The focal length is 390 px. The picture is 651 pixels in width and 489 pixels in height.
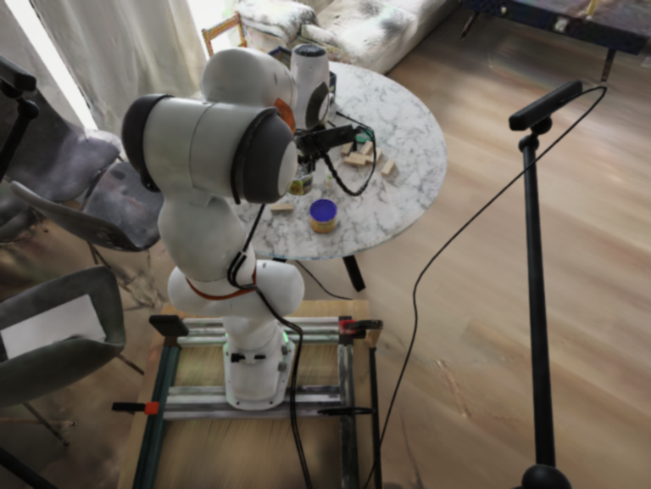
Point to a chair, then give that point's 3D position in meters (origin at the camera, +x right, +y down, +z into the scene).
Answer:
[41, 378], at (-0.777, 0.365, 1.058)

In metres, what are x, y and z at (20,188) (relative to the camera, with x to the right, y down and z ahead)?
(-0.988, -0.183, 1.254)

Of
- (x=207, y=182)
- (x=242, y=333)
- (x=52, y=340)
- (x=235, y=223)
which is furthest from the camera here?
(x=52, y=340)

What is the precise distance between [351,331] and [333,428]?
0.242 m

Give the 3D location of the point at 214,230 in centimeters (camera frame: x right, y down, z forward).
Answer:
(-13.6, -1.7, 47.5)

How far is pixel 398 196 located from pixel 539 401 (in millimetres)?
902

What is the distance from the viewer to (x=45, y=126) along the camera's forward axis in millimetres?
1845

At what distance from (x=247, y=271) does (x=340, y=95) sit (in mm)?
1238

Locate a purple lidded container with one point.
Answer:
[328,210]

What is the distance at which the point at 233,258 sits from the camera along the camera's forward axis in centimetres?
52.8

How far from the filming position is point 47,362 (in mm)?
1017

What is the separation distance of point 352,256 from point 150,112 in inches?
58.79

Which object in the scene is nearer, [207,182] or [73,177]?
[207,182]

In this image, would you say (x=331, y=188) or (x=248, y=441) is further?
(x=331, y=188)

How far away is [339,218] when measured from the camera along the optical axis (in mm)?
1277

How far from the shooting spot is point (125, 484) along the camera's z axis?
2.926ft

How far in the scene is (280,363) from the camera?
37.00 inches

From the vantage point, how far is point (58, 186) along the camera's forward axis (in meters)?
1.684

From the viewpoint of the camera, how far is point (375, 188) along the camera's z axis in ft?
4.427
